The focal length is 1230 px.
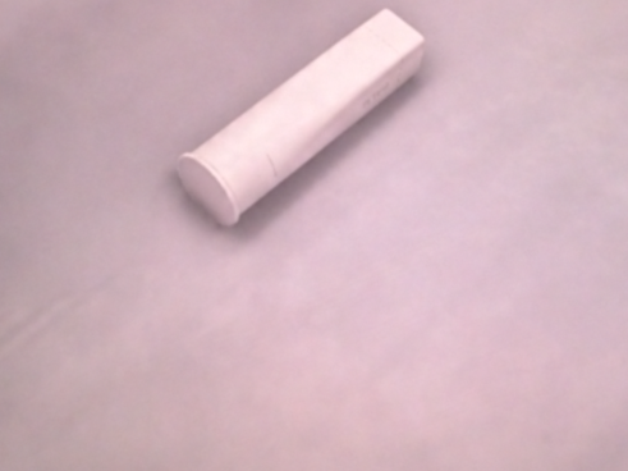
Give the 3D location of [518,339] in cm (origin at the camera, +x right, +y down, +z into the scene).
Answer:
(6.0, 3.0, 36.0)

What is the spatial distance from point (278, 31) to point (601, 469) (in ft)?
0.578

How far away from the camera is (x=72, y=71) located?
39.9 centimetres

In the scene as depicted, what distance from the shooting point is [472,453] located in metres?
0.342

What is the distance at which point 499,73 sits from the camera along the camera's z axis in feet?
1.336

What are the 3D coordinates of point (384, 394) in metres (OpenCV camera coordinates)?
(0.020, 0.045, 0.349)

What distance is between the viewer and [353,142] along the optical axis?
39.1 centimetres

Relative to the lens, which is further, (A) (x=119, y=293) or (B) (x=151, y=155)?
(B) (x=151, y=155)

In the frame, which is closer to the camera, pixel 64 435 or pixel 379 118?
pixel 64 435

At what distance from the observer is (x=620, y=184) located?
38.8 centimetres

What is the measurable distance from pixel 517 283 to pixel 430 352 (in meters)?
0.036

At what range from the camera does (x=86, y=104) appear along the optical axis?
1.290 ft

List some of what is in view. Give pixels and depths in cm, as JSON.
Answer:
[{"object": "white tube bottle", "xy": [360, 78], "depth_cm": 37.9}]

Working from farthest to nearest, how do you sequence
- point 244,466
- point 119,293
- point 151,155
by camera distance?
point 151,155 → point 119,293 → point 244,466

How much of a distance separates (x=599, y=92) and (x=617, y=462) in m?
0.127

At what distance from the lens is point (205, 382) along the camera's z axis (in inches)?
13.72

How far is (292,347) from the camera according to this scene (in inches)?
13.98

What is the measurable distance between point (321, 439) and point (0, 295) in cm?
10.3
